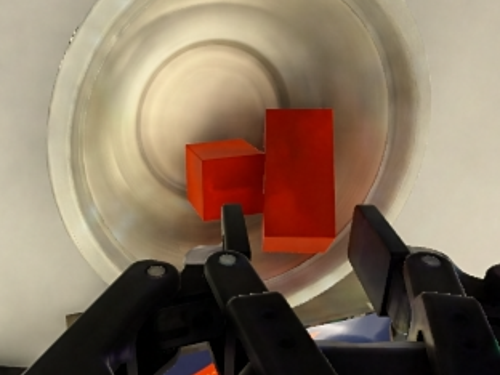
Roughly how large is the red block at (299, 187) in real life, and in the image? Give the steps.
Physical size: about 6.5 cm
Opposite edges: (299, 109), (299, 253)
Apparent size = 253 - 109 = 144 px
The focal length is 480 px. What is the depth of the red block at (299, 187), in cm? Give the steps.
Depth = focal length * physical size / apparent size = 480 * 6.5 / 144 = 21.7 cm
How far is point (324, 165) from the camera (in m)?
0.204
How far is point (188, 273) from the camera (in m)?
0.129
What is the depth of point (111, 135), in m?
0.213
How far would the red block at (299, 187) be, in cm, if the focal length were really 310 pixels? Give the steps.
Depth = focal length * physical size / apparent size = 310 * 6.5 / 144 = 14.0 cm
